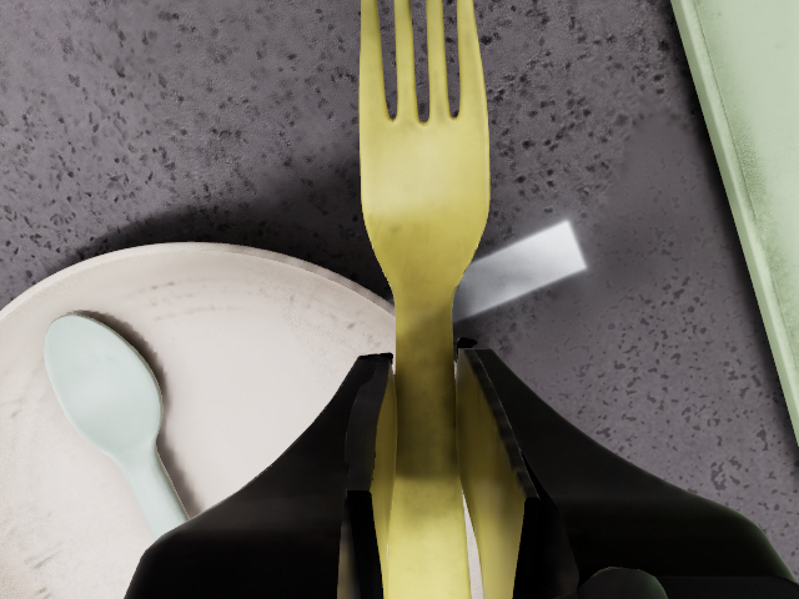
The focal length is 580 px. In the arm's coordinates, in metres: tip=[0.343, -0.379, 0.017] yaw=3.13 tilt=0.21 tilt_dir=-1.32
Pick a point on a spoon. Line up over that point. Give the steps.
Spoon: pixel (109, 404)
Spot straight below the gripper: (426, 343)
Offset right in the image ≈ -0.111 m
Offset up in the image ≈ -0.027 m
Image right, in the arm's axes = (cos(yaw), sin(yaw)) = (cos(3.13), sin(3.13)) = (-1.000, 0.012)
Image up, in the arm's axes = (-sin(yaw), cos(yaw)) = (-0.012, -1.000)
Move = offset right × image right + offset up × image up = -0.111 × (-1.000, 0.012) + (-0.027) × (-0.012, -1.000) = (0.111, 0.026) m
New position = tip + move = (0.343, -0.379) + (0.111, 0.026) = (0.454, -0.353) m
Length of the move = √(0.111² + 0.026²) = 0.114 m
Lined up before the move (within 0.02 m)? 0.114 ≥ 0.02, so no
